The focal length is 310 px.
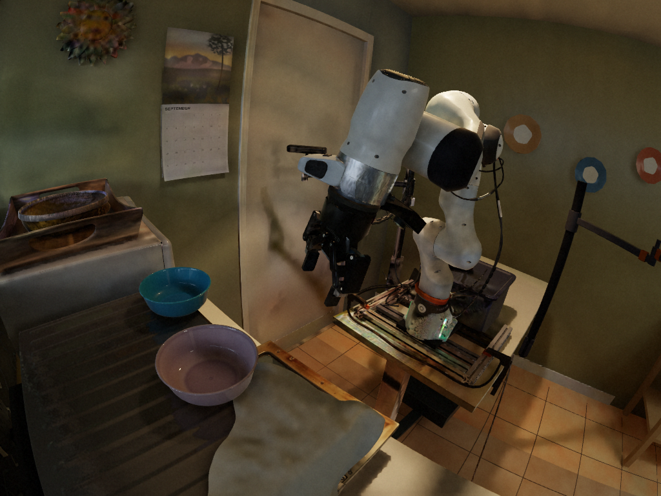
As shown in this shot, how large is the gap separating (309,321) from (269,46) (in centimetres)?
175.0

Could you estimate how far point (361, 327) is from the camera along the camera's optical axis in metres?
1.132

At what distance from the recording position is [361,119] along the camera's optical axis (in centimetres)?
36.3

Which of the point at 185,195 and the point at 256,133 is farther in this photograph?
the point at 256,133

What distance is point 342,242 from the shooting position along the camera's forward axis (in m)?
0.437

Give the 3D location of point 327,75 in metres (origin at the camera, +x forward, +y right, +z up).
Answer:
(1.561, -0.016, 0.960)

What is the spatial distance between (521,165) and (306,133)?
139.0 cm

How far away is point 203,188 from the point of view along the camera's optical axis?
124.9cm

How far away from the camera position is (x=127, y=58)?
0.805 meters

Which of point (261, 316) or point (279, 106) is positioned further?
point (261, 316)

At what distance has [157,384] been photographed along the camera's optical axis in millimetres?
299

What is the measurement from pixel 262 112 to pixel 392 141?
3.876 ft

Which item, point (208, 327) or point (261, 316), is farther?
point (261, 316)

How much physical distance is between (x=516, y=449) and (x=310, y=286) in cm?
167.4

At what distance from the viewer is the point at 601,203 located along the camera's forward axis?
1.422 metres

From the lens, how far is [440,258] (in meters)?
0.904

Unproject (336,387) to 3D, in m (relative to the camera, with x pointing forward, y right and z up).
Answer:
(0.572, 0.012, -0.272)
